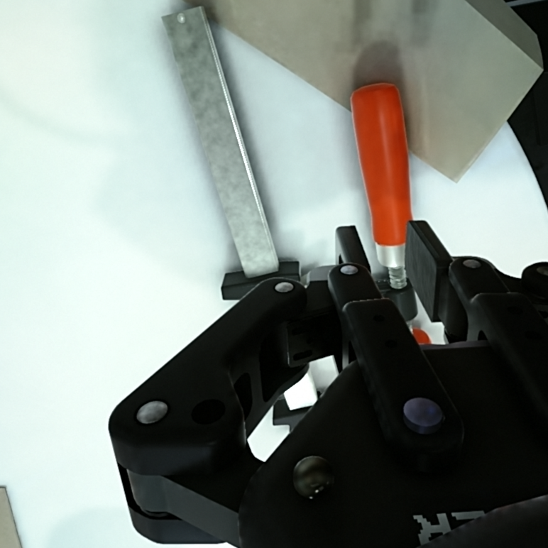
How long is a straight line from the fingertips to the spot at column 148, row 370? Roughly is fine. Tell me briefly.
18 cm away.
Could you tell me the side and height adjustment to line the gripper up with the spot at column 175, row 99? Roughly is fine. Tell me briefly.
Move the gripper 9 cm to the left and 5 cm up.
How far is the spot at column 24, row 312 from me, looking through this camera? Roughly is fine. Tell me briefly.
The camera is 25 cm from the spot at column 24, row 312.
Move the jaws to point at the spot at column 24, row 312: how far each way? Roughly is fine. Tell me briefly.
You'd go 19 cm to the left and 7 cm down.
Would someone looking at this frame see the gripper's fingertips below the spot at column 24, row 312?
No.
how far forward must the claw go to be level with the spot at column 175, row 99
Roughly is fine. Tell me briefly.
7 cm from the fingertips.
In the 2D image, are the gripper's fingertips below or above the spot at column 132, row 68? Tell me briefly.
In the 2D image, the gripper's fingertips are below the spot at column 132, row 68.
